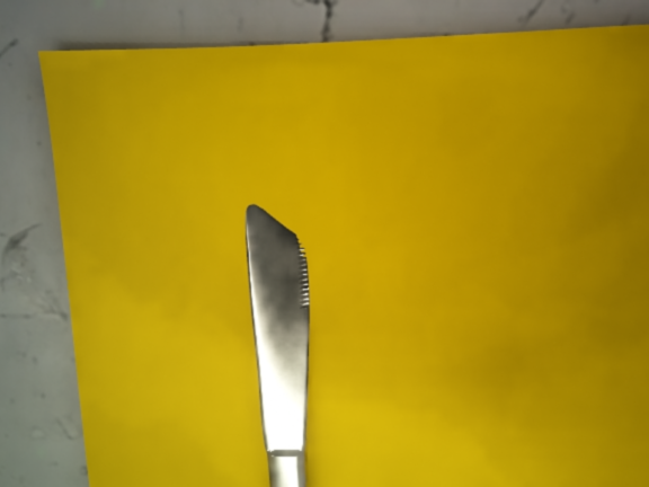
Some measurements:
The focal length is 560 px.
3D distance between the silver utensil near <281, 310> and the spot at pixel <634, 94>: 3.9 in
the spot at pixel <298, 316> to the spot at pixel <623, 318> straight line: 3.2 in
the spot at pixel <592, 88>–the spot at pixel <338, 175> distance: 2.5 in
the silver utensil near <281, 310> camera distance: 5.6 in
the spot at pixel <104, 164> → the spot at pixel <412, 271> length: 3.2 in
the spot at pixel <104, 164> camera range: 5.6 in
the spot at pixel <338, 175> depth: 5.4 in
